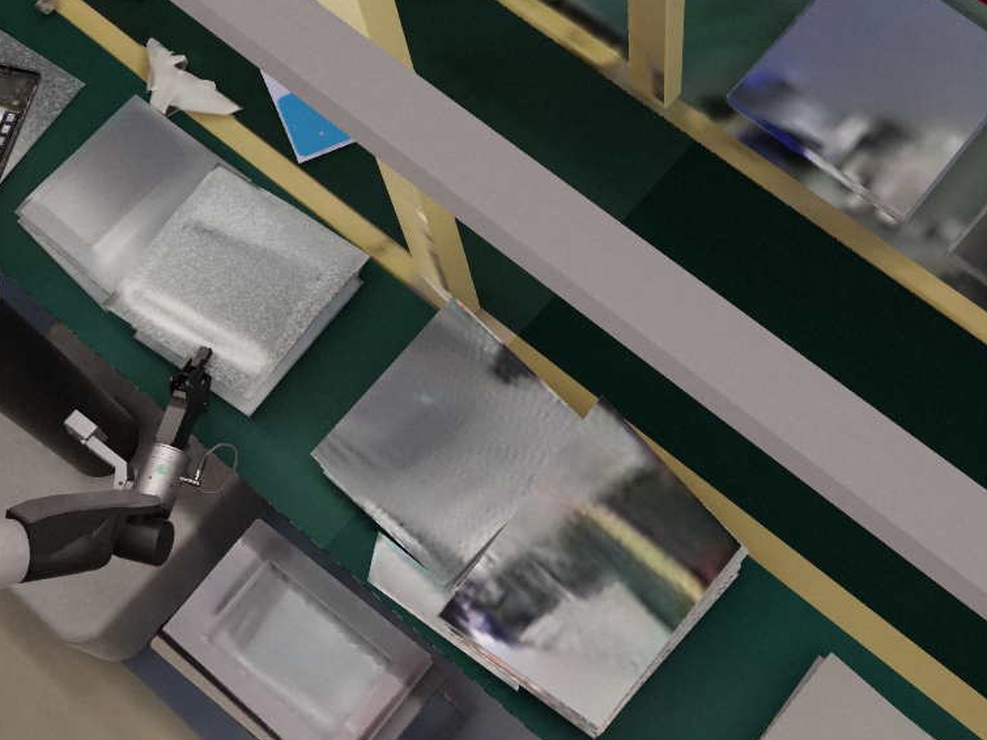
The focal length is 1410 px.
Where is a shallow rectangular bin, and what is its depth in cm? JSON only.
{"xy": [285, 646], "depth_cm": 217.0}
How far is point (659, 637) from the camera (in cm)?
163.7
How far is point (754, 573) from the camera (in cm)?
179.6
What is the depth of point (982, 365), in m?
1.870
